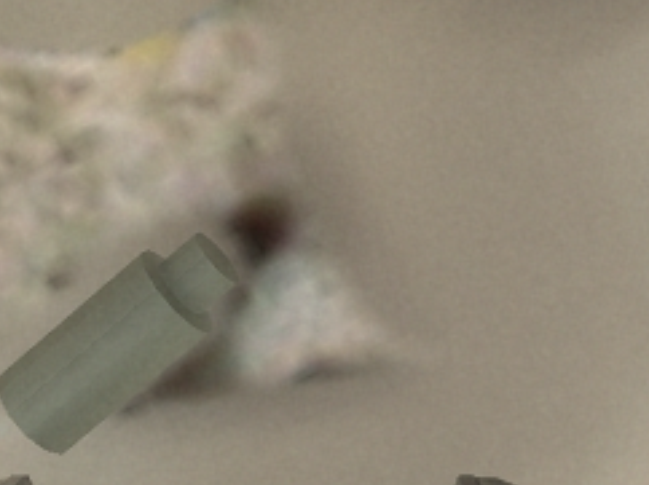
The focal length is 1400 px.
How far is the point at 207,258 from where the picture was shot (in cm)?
32.7

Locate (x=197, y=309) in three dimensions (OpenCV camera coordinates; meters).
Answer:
(-0.031, 0.016, 0.333)

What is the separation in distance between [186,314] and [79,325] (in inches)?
1.04

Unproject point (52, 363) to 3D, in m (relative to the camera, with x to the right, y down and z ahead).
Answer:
(-0.065, 0.029, 0.332)

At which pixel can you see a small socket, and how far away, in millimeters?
(33, 397), 332 millimeters

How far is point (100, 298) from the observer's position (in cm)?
33.3

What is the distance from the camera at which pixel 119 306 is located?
32.8cm

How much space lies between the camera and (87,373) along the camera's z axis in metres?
0.330

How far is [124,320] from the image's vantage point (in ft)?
1.072

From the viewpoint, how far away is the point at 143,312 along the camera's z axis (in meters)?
0.326

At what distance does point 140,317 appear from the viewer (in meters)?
0.326

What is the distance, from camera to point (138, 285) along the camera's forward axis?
32.7cm
